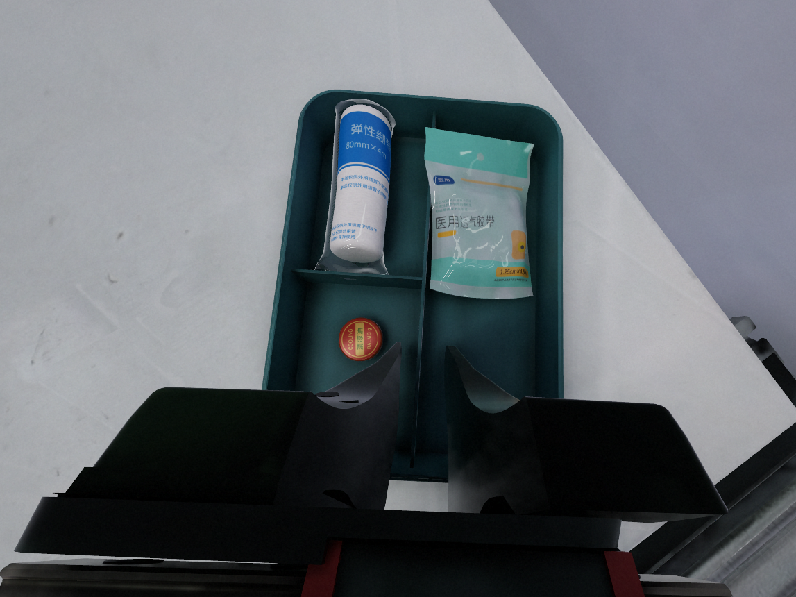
The lateral correction needed for the small teal packet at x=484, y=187 is to the right.
The sideways correction needed to align the end effector with the spot at x=41, y=204 is 25.8 centimeters to the left.
I need to move sideways to line up with the spot at x=55, y=119, and the move is 26.1 centimeters to the left.
In the pointing direction, the distance still to close between the jaws and the small teal packet is 8.7 centimeters.
Relative to my fingers, the spot at x=7, y=134 is on my left.
The image puts the spot at x=41, y=204 at a depth of 17.6 centimeters.
Seen from the camera, the spot at x=55, y=119 lies at a depth of 18.3 centimeters.
